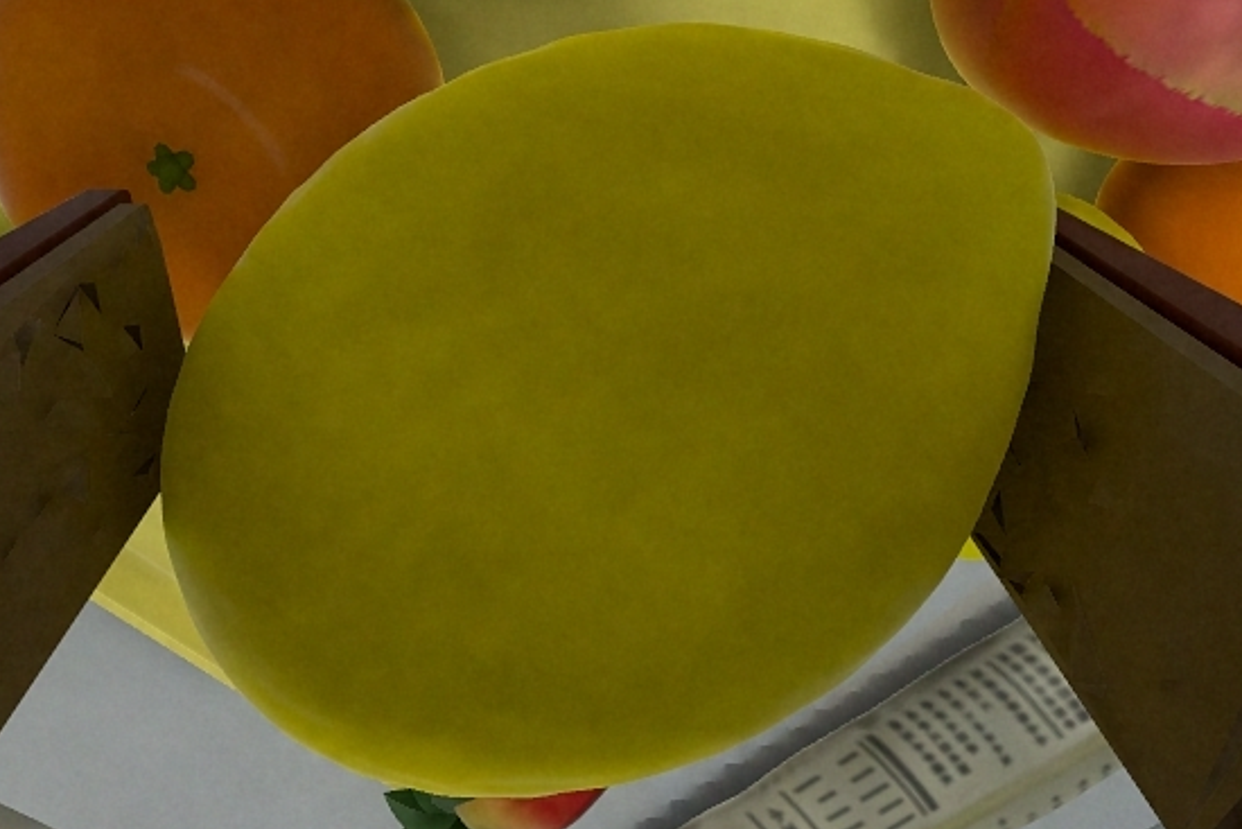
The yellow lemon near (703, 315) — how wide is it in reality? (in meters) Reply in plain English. About 0.052 meters.
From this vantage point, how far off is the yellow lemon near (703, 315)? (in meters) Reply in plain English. Around 0.042 meters.
